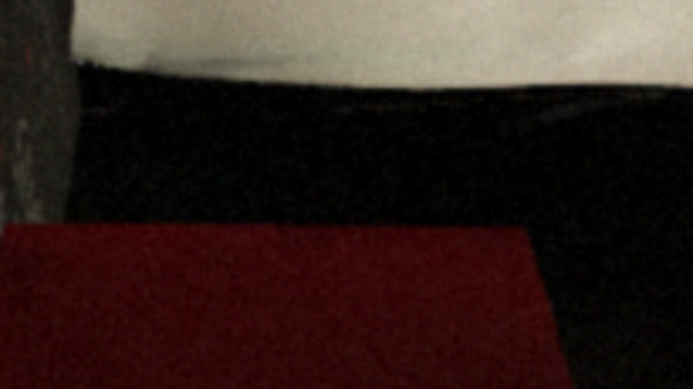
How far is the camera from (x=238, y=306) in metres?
0.146

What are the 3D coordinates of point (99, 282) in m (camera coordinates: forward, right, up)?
(0.146, -0.044, -0.016)

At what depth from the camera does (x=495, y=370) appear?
0.470 feet

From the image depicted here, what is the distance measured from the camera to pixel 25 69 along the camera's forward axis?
405 mm

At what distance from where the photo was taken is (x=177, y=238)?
0.155 meters

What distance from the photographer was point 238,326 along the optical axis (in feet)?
0.470

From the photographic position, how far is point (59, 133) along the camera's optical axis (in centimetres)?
48.7

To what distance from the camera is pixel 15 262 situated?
14.8cm

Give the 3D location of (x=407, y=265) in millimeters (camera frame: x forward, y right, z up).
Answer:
(157, 10, -13)

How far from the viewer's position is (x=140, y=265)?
150 millimetres

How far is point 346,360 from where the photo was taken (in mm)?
141
